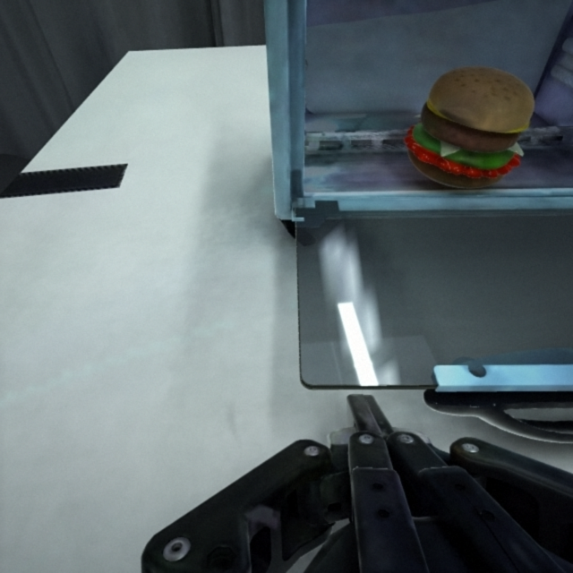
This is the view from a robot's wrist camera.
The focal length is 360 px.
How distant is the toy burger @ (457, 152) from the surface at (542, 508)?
0.214 m.
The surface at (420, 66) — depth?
0.338 m.
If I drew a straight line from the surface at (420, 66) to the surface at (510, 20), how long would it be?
0.078 m.
